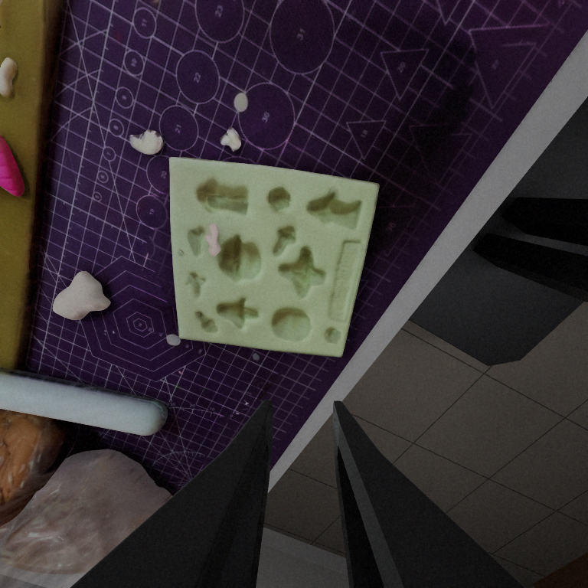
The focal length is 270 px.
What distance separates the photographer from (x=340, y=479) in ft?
0.278

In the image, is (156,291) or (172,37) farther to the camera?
(156,291)

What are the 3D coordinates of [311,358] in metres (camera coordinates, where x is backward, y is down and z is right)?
(-0.198, 0.048, 0.013)

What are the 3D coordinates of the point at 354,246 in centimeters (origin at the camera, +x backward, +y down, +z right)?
(-15.4, -2.7, 3.5)

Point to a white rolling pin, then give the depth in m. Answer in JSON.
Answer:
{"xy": [45, 390], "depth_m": 0.194}

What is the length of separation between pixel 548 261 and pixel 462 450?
3.740 feet

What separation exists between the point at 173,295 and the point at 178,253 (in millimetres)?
40

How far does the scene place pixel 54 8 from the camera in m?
0.127

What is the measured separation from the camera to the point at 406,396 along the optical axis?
1.136 metres

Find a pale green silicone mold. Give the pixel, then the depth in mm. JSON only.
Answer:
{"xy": [253, 287], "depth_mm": 163}

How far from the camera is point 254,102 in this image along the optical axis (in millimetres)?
142

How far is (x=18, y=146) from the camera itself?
14.6 centimetres

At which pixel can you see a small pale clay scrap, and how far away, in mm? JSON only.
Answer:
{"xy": [143, 143], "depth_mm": 146}

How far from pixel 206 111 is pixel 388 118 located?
9.7 cm

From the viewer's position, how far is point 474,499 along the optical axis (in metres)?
1.352

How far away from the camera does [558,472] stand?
126.2 centimetres

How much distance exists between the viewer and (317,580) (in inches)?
55.97

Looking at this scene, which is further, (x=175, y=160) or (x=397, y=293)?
(x=397, y=293)

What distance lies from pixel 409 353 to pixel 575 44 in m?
1.046

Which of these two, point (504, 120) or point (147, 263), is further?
point (147, 263)
